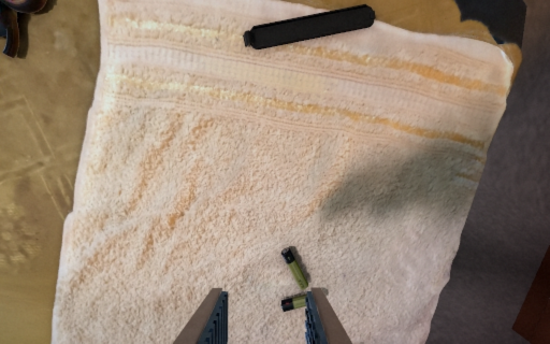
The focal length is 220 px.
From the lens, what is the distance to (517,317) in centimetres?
118.6

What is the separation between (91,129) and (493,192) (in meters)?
1.551

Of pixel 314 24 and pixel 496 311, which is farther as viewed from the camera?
pixel 496 311

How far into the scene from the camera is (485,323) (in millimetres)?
1182

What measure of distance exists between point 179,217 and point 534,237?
1747 mm

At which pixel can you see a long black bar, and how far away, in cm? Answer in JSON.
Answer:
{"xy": [315, 23], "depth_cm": 18.7}

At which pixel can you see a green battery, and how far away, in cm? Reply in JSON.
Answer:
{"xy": [301, 302], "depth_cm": 21.2}

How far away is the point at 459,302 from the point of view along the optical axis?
1155 millimetres

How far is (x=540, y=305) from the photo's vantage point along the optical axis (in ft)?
3.648

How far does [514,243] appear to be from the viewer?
1.130 metres

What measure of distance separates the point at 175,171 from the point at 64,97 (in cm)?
11.3

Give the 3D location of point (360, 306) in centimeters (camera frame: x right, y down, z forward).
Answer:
(9.0, 14.3, 22.9)

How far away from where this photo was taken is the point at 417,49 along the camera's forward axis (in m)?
0.198

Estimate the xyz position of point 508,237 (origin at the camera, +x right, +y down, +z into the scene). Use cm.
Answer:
(121.4, 33.8, 112.3)

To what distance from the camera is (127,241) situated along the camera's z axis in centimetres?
20.4

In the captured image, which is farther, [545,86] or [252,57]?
[545,86]

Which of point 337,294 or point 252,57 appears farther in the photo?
point 337,294

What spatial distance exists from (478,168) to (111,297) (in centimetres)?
38.5

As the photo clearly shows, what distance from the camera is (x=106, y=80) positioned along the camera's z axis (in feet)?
0.607
